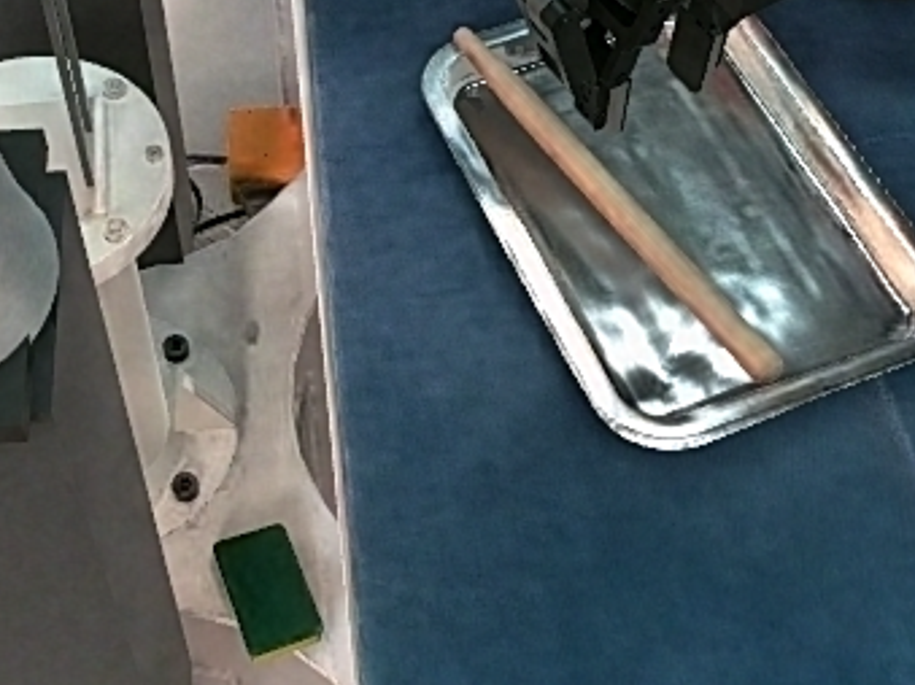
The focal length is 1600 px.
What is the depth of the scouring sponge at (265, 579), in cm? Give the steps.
Actual span ≈ 10.6 cm
Edges: (248, 531), (290, 652)
Span in pixels = √((290 - 248)² + (652 - 531)²) = 128 px
Depth = focal length × actual span / span in pixels = 1600 × 10.6 / 128 = 132.5 cm
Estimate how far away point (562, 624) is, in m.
0.665
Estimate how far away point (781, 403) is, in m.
0.696
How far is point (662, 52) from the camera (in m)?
0.836
